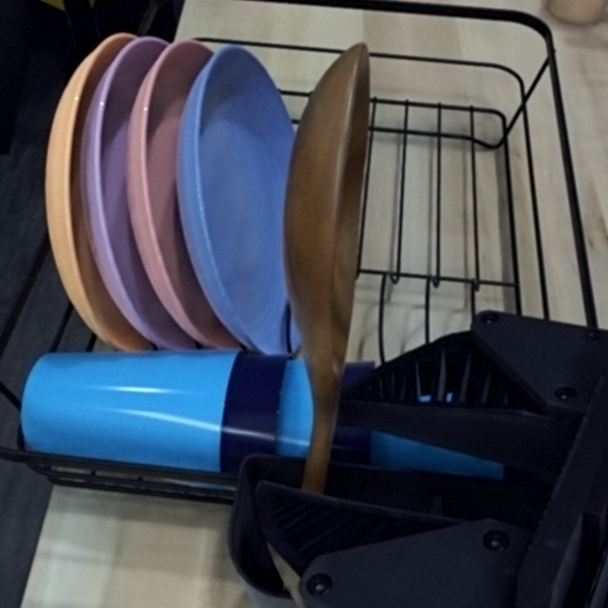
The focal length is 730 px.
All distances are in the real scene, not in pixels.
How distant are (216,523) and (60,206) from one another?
19.0 cm

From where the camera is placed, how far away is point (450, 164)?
1.925 feet

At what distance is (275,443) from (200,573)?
0.329 feet

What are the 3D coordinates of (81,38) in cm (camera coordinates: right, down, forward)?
(-48.8, -58.2, 161.7)

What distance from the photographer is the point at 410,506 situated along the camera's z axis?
1.006ft

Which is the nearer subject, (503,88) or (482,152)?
(482,152)

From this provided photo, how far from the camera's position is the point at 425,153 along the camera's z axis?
0.59 meters

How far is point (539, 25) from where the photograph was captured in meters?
0.54

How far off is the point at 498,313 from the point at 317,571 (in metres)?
0.12

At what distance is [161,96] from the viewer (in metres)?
0.40

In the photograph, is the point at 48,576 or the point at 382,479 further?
the point at 48,576

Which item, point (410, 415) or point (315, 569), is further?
point (410, 415)

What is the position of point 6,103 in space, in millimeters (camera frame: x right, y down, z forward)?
(-748, -503, 1851)

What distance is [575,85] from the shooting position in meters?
0.66

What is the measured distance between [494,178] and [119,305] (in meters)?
0.34

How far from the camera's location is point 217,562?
0.39 meters

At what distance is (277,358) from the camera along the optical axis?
363 millimetres
